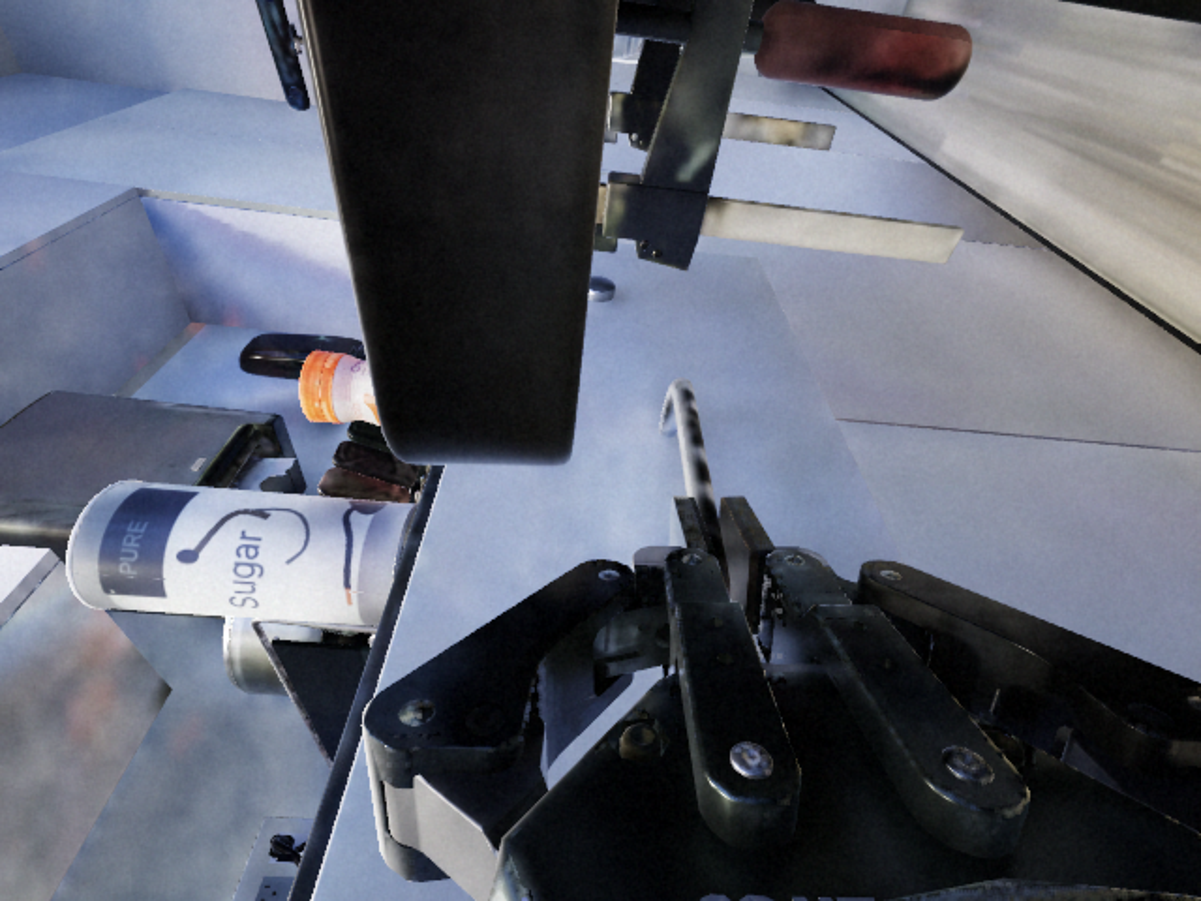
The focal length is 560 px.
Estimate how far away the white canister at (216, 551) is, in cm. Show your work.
True size ≈ 17.4 cm
Edge pixels: (75, 541), (397, 566)
Apparent size = √((397 - 75)² + (566 - 541)²) = 323 px
Depth = focal length × true size / apparent size = 560 × 17.4 / 323 = 30.2 cm
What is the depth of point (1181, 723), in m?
0.077
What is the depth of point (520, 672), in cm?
8.8
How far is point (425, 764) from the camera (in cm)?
7.5
